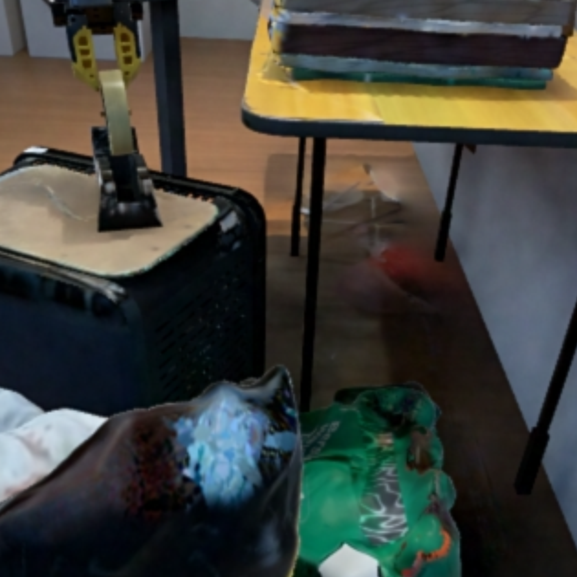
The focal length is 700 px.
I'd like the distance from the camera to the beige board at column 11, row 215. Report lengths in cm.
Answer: around 89.5 cm
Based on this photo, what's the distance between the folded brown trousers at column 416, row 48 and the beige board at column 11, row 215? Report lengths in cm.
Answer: around 54.7 cm
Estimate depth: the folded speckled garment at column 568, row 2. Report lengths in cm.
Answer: around 89.2 cm
